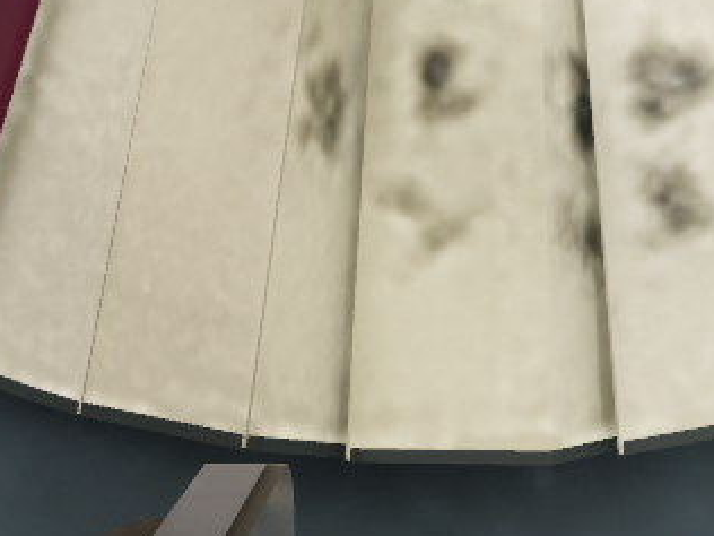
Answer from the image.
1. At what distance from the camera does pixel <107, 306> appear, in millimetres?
The range from the camera to pixel <107, 306> is 254 millimetres.
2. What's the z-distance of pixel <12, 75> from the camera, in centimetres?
The range from the camera to pixel <12, 75> is 25.9 centimetres.
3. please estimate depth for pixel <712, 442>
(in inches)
Relative to the camera, pixel <712, 442> sits at a depth of 10.8 inches.
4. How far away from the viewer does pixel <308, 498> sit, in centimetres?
The distance between the lens and pixel <308, 498> is 27.1 centimetres.
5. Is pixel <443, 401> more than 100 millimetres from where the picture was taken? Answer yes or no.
Yes
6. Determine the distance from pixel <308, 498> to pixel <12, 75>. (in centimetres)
Pixel <308, 498> and pixel <12, 75> are 8.2 centimetres apart.
